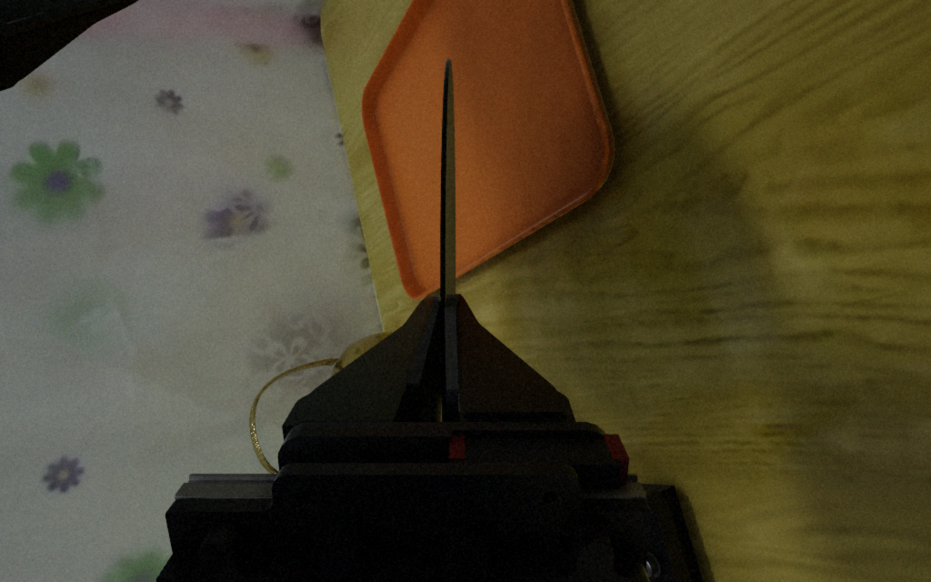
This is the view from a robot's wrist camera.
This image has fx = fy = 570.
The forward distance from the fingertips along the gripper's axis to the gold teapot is 12.1 inches.
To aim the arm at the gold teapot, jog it 3.2 inches left and 5.4 inches down.
